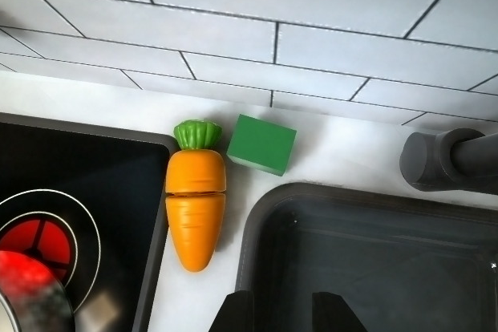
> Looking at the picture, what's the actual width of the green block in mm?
About 36 millimeters
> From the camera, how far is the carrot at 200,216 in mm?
About 169 millimeters
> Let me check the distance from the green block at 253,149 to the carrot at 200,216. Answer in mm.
About 49 millimeters
